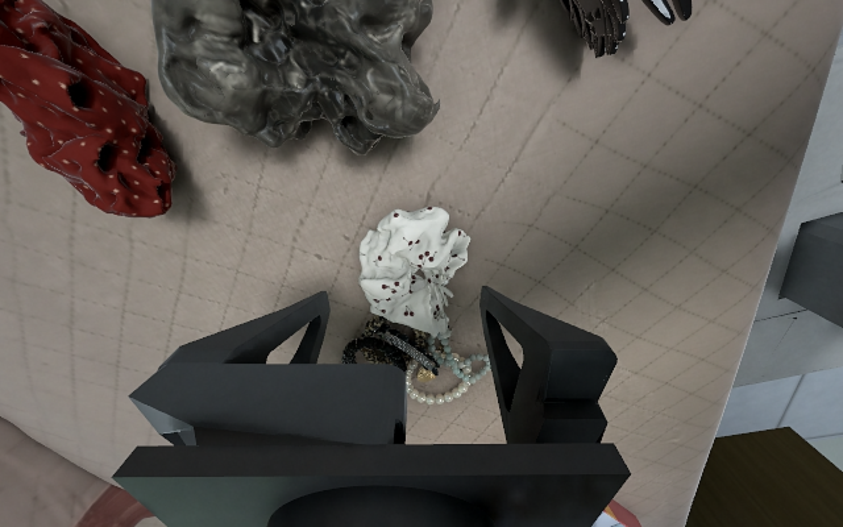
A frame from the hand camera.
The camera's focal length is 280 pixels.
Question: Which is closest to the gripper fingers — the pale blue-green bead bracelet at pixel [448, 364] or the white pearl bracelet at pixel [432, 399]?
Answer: The pale blue-green bead bracelet.

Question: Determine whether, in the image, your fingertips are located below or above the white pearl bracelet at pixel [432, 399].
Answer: In the image, the fingertips are above the white pearl bracelet at pixel [432, 399].

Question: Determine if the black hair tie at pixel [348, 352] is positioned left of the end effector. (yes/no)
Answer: Yes.

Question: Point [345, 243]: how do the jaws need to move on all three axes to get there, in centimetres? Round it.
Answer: Left 4 centimetres, then up 1 centimetre, then forward 5 centimetres.

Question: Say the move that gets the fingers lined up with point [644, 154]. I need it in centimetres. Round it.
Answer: Right 14 centimetres, then up 7 centimetres.

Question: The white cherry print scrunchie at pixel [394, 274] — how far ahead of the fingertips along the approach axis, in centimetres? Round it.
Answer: Roughly 3 centimetres.

